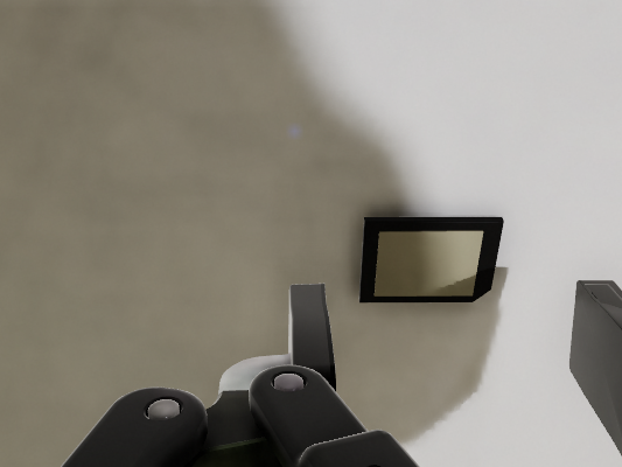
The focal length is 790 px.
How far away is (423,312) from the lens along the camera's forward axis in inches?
7.88

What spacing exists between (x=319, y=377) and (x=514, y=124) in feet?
0.262

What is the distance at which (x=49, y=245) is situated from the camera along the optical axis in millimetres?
185

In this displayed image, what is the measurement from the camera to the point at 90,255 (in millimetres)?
187

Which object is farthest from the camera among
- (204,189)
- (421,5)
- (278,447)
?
(204,189)

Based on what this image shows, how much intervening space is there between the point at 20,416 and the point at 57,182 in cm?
7.8

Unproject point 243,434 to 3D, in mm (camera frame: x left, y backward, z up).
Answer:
(10, -118, -30)

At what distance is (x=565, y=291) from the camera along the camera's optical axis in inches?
7.77

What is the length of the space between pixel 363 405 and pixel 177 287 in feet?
0.208

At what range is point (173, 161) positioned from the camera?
17.3cm

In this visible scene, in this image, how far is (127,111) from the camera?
6.54 inches

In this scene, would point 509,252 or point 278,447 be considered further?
point 509,252

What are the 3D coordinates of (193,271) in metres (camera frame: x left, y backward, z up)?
(0.028, -0.191, -0.009)

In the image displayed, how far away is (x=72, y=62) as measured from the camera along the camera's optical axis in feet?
0.524

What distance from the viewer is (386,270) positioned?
0.188m

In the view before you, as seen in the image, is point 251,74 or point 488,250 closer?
point 251,74

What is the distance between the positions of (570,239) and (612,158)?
0.89 inches
